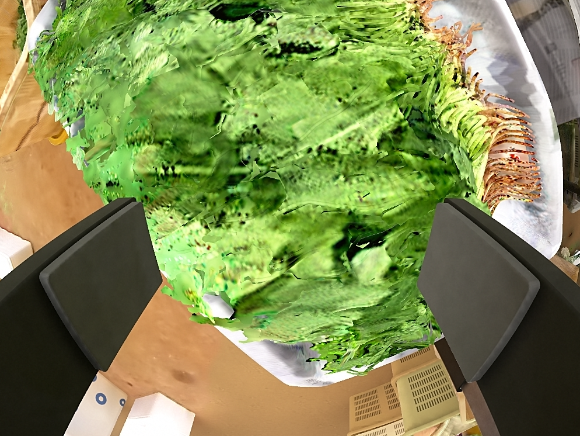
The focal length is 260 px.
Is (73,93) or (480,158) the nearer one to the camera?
(73,93)

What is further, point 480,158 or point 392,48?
point 480,158

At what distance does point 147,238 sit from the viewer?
0.209 ft

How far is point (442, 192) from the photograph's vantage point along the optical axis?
0.10 metres

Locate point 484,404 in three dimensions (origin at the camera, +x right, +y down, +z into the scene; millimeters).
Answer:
(364, 346, 291)

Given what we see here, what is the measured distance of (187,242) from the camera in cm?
12.4

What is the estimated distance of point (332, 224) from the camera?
0.383 feet

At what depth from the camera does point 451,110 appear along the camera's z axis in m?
0.16

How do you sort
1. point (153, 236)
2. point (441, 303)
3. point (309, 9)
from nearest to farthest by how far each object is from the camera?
point (441, 303), point (309, 9), point (153, 236)

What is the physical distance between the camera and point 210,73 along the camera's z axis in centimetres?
10.3

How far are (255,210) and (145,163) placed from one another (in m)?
0.07

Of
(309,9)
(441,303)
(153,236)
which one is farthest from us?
(153,236)

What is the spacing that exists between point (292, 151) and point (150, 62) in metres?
0.08

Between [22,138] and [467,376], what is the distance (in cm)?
89.9

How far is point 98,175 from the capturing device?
16.7 cm

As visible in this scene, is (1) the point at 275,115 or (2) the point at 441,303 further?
(1) the point at 275,115

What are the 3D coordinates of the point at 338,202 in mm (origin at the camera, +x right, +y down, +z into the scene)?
(23, -7, 119)

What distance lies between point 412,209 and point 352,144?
4.1 cm

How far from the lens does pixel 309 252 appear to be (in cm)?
11.6

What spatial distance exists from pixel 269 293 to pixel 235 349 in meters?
1.55

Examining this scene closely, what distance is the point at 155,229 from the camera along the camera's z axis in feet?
0.46

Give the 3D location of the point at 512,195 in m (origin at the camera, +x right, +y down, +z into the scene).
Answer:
(0.285, -0.029, 0.242)
